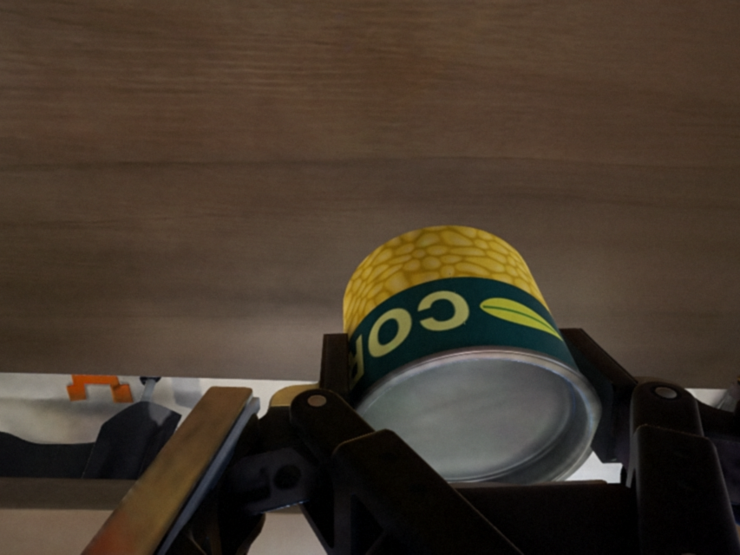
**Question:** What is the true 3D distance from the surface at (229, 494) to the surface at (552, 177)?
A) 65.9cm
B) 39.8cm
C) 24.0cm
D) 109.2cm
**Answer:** C) 24.0cm

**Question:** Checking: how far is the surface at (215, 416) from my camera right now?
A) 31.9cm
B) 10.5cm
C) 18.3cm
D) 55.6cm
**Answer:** B) 10.5cm

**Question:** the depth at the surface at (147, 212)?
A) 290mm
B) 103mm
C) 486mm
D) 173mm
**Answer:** A) 290mm

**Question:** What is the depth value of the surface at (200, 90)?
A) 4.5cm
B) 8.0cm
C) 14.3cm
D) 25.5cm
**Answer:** D) 25.5cm

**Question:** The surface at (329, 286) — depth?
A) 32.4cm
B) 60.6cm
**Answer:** A) 32.4cm

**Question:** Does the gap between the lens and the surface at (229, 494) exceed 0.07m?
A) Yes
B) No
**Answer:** A) Yes

